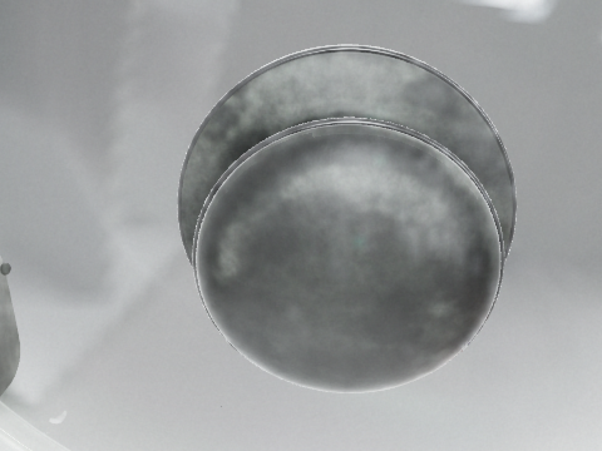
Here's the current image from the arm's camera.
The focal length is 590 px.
Quick one: depth of point (506, 150) (mm)? Just the number.
Answer: 98
How much distance separates the camera from point (463, 343) (mm)? Just the number.
Answer: 90
If I'm looking through this camera, how far away is point (410, 83) (mm)? Just the number.
Answer: 93
